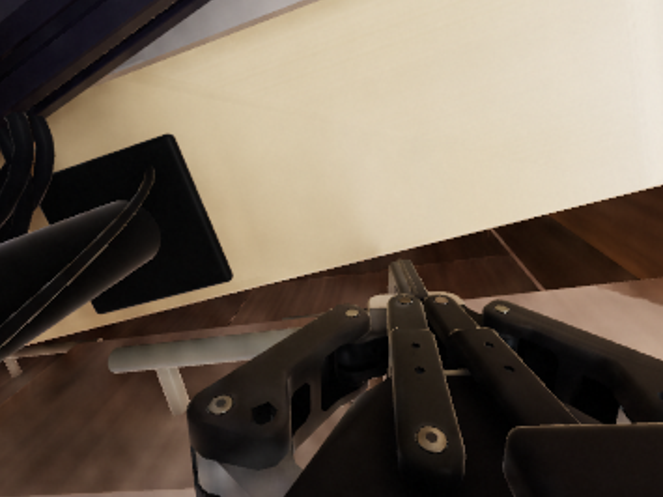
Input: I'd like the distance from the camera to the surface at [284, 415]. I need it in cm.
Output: Estimated at 8 cm.
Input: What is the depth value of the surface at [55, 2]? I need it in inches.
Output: 5 in.
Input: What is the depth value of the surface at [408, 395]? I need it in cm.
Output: Around 8 cm.
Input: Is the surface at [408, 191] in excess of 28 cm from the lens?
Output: no
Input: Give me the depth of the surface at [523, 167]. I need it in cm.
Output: Its depth is about 16 cm.
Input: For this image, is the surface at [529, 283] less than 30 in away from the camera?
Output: yes
